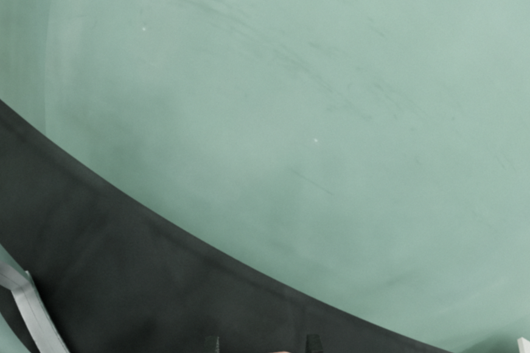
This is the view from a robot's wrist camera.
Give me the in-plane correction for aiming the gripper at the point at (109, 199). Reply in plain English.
177mm to the left and 76mm up in the end effector's frame.

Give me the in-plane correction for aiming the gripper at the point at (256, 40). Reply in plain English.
0mm to the left and 319mm up in the end effector's frame.

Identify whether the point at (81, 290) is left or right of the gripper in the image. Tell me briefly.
left

